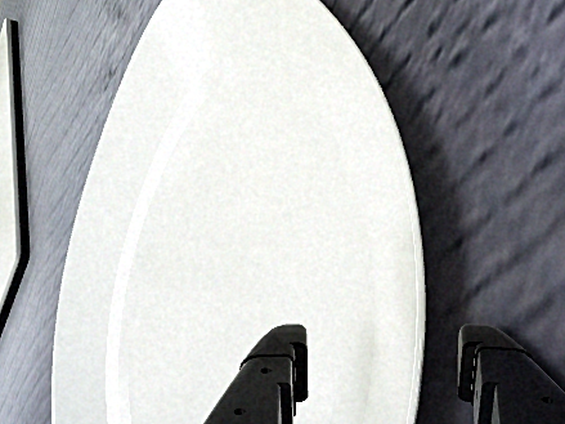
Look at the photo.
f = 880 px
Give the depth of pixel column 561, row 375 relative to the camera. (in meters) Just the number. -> 0.137
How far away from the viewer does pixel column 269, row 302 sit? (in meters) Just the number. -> 0.215
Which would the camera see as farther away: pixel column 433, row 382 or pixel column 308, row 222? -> pixel column 308, row 222
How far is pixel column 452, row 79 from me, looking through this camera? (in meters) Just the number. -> 0.171
